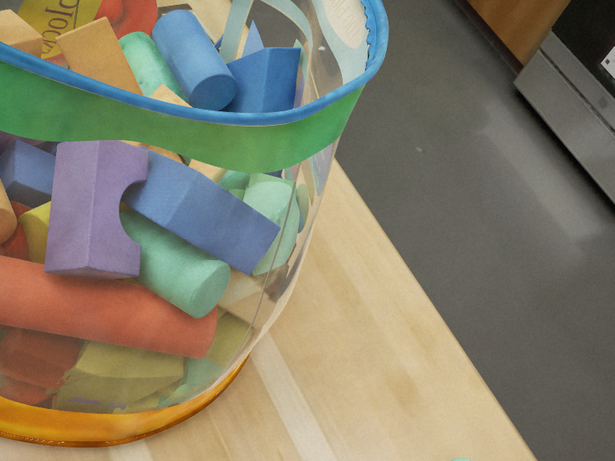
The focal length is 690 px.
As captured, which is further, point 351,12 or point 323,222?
point 323,222

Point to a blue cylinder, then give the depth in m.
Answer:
(194,78), 0.493 m

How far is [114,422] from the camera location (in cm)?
46.7

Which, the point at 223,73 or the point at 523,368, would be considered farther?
the point at 523,368

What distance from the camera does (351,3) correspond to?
1.502ft

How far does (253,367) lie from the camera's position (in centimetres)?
56.6

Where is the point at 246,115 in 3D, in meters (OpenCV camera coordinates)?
(-0.026, -0.050, 0.300)

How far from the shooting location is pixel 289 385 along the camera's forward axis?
0.57m

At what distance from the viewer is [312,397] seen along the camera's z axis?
0.57 m

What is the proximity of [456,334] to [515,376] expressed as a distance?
20.9 centimetres

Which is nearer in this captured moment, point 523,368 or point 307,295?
point 307,295

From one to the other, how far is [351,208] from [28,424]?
38.6 centimetres

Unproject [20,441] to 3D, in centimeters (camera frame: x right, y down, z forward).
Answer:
(-19.2, 14.1, 46.5)

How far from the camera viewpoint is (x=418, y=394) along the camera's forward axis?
60.6 centimetres

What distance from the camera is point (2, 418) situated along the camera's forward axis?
45.2 cm

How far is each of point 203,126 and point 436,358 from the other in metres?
0.41

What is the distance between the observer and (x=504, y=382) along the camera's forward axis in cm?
200.7

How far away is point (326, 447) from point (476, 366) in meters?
1.56
